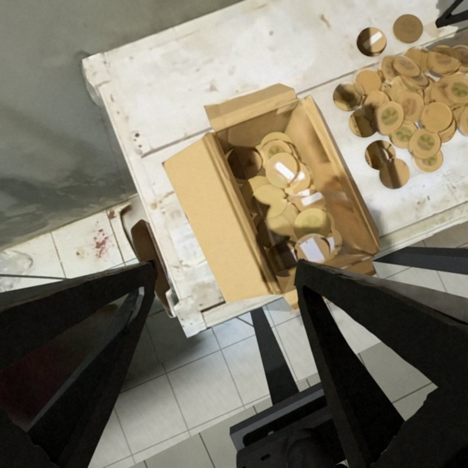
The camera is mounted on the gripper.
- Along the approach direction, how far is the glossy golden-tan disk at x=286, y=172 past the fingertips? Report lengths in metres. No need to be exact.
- Approx. 0.21 m.
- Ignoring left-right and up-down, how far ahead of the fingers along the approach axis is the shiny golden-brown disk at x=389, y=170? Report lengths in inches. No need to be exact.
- Around 10 in to go.
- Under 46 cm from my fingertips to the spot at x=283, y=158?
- Yes.
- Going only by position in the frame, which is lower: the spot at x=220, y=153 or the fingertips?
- In the frame, the fingertips appear lower than the spot at x=220, y=153.
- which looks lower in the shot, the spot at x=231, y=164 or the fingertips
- The fingertips are lower in the shot.
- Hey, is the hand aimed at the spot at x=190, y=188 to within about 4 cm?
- No.
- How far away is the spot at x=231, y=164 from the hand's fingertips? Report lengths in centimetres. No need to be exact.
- 23 cm.
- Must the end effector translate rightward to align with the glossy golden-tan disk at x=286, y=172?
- Yes.
